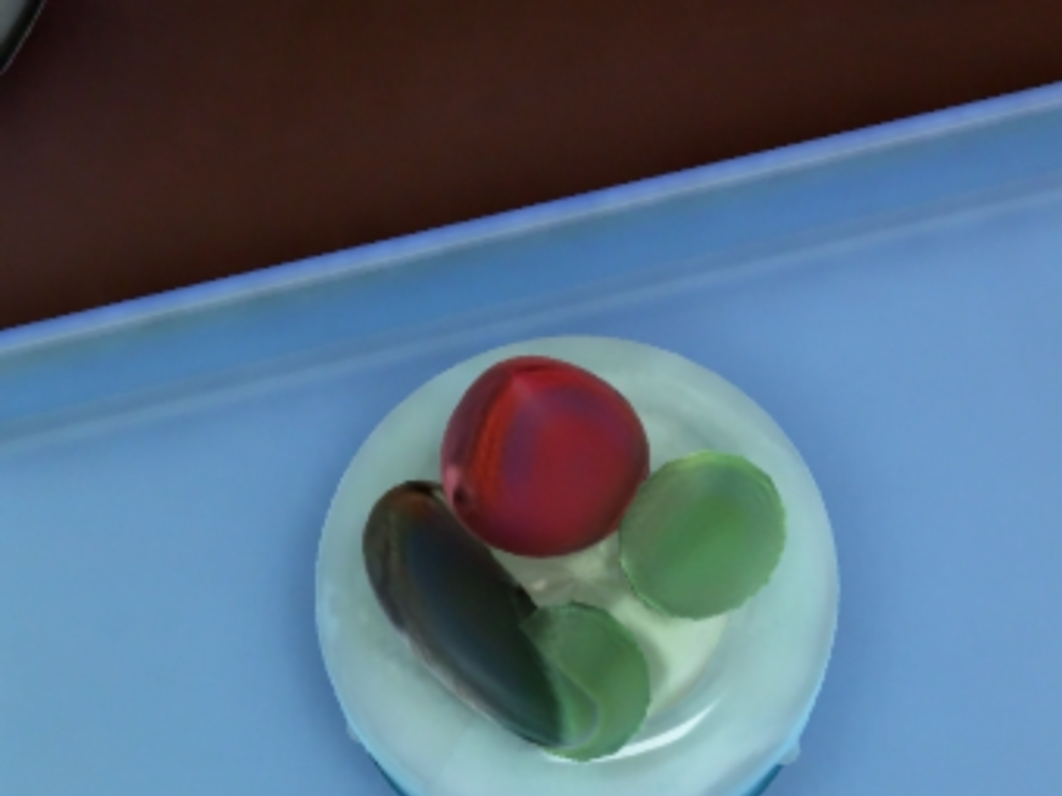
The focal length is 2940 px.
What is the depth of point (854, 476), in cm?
41.5
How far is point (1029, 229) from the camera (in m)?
0.429
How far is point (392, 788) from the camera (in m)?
0.398
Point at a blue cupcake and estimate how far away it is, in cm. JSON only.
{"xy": [616, 513], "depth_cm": 35.9}
